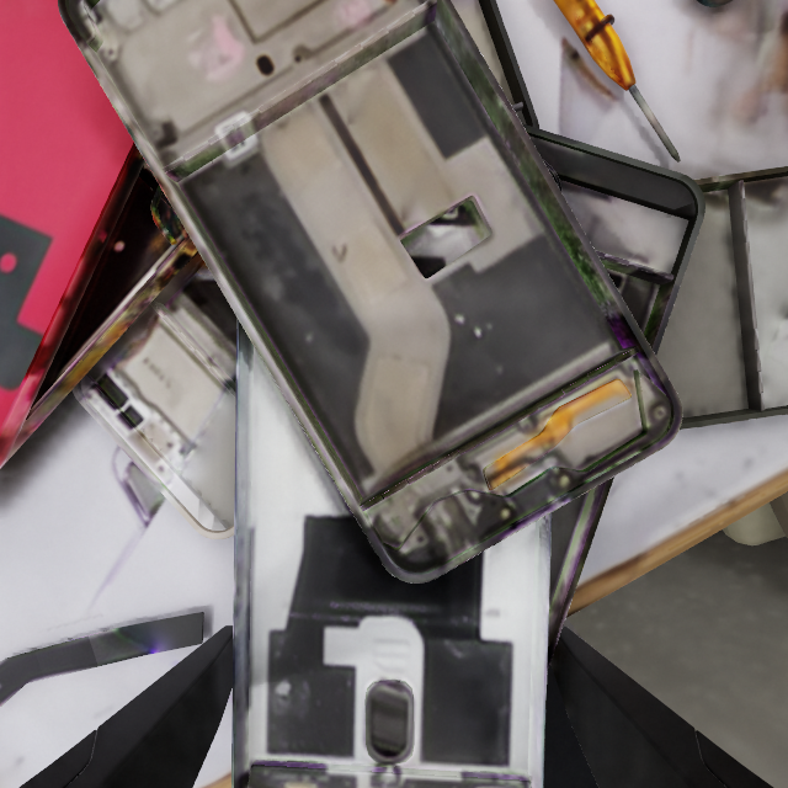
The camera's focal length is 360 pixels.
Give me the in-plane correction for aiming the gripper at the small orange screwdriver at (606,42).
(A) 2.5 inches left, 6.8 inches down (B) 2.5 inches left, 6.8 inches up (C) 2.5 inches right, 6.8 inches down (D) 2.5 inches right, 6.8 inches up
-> D
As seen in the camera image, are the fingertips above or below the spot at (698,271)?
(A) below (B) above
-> A
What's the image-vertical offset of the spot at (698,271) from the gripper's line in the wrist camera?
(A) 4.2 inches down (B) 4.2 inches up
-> B
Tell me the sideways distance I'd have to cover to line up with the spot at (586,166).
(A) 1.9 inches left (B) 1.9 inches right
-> B
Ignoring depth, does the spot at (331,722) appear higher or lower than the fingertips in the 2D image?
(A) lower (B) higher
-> A
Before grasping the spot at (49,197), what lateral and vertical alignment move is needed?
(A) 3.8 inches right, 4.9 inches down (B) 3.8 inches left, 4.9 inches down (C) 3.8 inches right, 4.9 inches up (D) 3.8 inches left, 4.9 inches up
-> D
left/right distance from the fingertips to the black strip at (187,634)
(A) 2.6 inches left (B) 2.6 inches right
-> A
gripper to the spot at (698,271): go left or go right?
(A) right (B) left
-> A
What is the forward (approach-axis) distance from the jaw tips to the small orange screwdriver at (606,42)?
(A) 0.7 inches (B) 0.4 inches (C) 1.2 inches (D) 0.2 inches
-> C
